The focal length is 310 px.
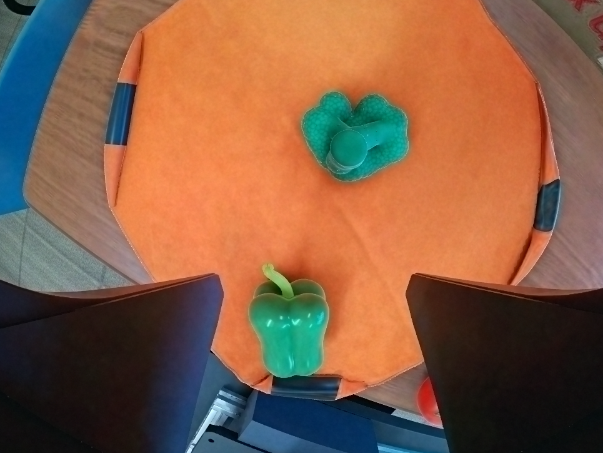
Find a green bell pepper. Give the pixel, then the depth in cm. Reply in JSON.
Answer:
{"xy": [286, 348], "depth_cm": 16.3}

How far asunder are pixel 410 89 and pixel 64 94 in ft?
0.820

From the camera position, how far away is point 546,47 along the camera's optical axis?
0.156 metres

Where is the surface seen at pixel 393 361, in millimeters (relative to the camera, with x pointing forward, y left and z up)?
(208, -68, -100)

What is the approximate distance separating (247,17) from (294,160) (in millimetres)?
98

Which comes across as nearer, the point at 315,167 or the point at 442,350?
the point at 442,350

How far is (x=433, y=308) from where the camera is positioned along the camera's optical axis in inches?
3.36

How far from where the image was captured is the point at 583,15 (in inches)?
4.95

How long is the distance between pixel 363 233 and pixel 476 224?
0.079 meters

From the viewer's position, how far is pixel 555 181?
0.554ft

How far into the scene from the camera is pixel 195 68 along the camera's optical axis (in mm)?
171

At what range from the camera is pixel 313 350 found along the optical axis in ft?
0.546

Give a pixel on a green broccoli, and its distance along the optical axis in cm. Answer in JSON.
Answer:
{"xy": [342, 152], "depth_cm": 12.9}

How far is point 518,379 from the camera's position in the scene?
0.044 meters

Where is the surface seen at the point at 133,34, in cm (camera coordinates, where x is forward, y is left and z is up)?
(16.7, 11.8, 13.3)

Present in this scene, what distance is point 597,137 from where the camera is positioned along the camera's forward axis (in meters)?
0.167

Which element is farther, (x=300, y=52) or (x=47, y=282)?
(x=47, y=282)

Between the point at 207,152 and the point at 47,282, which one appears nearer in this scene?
the point at 207,152

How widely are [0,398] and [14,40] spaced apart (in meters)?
1.783
